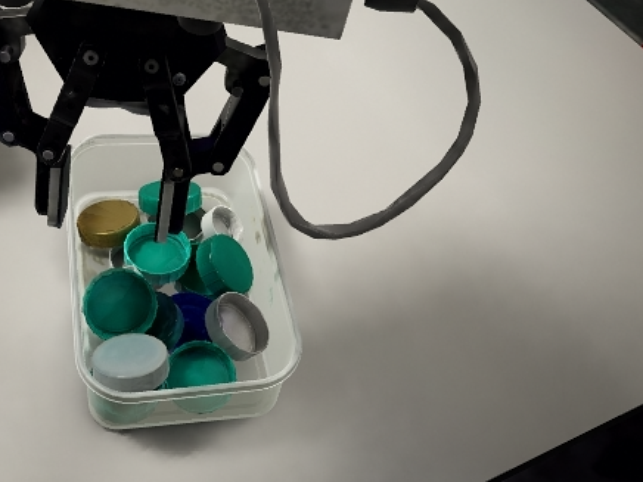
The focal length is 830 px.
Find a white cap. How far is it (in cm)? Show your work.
Pixel: (129, 370)
Endpoints: (91, 363), (169, 363)
Size in pixels = 169 − 91 = 78 px
True size ≈ 4.0 cm
Depth = focal length × true size ÷ size in pixels = 830 × 4.0 ÷ 78 = 42.6 cm
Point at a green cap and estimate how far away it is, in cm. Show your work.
Pixel: (111, 297)
Endpoints: (82, 308), (156, 296)
Size in pixels = √((156 − 82)² + (308 − 296)²) = 75 px
True size ≈ 4.0 cm
Depth = focal length × true size ÷ size in pixels = 830 × 4.0 ÷ 75 = 44.3 cm
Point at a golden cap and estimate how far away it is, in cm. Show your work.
Pixel: (109, 226)
Endpoints: (78, 230), (140, 217)
Size in pixels = √((140 − 78)² + (230 − 217)²) = 63 px
True size ≈ 3.9 cm
Depth = focal length × true size ÷ size in pixels = 830 × 3.9 ÷ 63 = 51.4 cm
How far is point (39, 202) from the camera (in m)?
0.406
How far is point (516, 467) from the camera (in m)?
0.471
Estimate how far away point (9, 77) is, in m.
0.368
